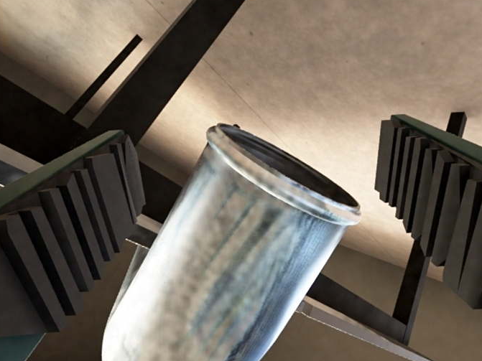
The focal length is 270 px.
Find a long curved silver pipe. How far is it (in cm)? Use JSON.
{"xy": [253, 222], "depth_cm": 12.3}
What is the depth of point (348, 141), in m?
1.829
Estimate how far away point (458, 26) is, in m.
0.871
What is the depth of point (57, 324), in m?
0.046
